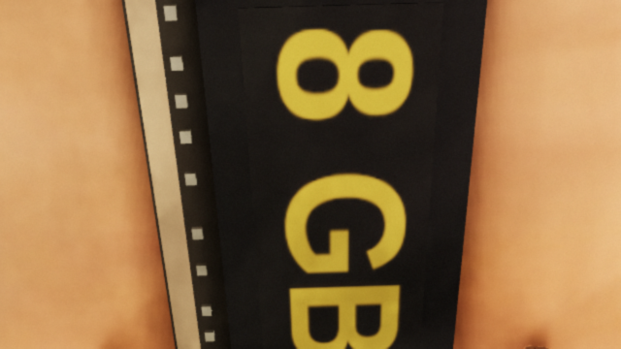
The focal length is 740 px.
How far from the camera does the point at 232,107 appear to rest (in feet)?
0.234

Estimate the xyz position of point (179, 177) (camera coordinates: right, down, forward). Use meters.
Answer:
(-0.014, 0.000, 0.078)

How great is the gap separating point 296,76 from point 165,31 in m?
0.013

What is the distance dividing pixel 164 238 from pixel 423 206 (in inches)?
1.13

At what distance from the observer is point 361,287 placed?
3.24 inches

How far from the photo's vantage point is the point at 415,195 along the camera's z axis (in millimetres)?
76

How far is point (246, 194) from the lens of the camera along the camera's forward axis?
3.00 inches

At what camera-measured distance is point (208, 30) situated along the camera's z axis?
6.7cm

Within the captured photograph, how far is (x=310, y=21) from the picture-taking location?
0.220ft

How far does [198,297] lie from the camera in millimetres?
86

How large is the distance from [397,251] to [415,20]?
0.026m

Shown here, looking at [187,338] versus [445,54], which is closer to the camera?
[445,54]

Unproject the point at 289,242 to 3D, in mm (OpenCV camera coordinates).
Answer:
(-2, 7, 79)

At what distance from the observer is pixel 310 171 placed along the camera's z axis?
0.075 meters

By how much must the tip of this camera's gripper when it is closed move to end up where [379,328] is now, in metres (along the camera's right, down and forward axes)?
(0.007, -0.011, -0.012)

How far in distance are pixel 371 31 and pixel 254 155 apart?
17 millimetres

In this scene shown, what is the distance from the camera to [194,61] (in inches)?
2.82

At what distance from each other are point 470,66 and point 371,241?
0.022 meters

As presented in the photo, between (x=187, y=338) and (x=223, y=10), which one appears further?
(x=187, y=338)

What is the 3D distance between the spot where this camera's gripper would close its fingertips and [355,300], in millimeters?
20

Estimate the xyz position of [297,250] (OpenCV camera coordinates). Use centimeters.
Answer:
(-0.1, 0.8, 8.0)
